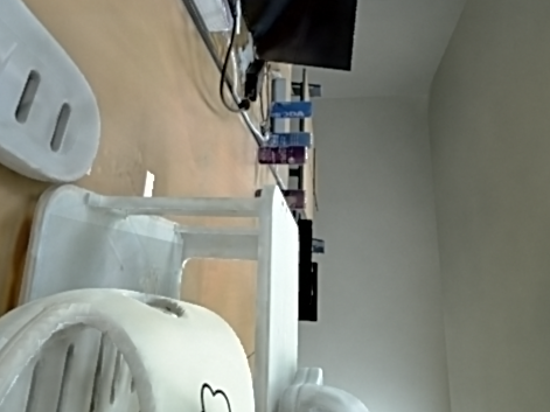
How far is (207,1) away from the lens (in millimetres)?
518

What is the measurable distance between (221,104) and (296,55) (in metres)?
0.350

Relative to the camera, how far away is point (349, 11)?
30.59 inches

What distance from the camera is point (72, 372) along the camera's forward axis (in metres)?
0.125

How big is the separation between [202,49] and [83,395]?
0.567 m

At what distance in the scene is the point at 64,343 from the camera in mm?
117

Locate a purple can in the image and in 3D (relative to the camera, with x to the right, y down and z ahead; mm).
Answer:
(285, 155), at (15, -143, 1081)

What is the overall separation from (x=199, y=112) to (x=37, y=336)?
0.543 m

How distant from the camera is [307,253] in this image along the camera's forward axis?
205.8 cm

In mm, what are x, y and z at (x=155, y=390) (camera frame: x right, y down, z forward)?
(-32, 47, 105)

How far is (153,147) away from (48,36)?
0.696 feet

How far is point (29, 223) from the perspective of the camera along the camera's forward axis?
0.255 meters

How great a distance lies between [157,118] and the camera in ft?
1.468

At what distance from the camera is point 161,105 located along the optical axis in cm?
45.9

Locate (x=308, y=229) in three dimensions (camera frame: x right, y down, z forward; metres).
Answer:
(0.143, 0.101, 2.076)
